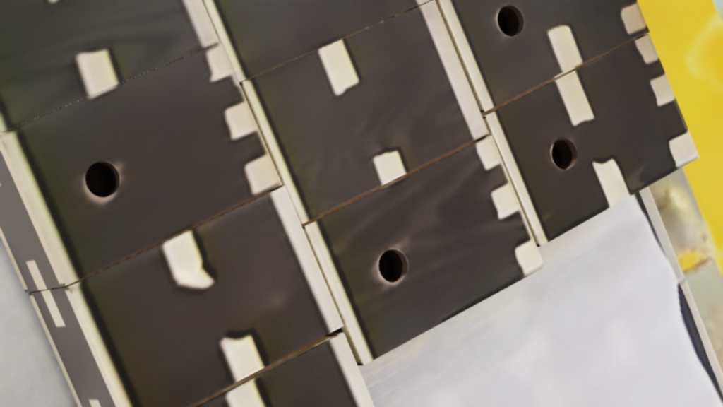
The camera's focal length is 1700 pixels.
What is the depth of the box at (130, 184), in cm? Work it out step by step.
Actual size ≈ 13.3 cm
Endpoints: (92, 94), (155, 243)
Size in the image = √((155 − 92)² + (243 − 94)²) = 162 px
Depth = focal length × actual size / size in the image = 1700 × 13.3 / 162 = 139.6 cm
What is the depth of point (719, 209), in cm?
217.2
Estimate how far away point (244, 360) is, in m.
1.45
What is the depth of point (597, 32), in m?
1.65
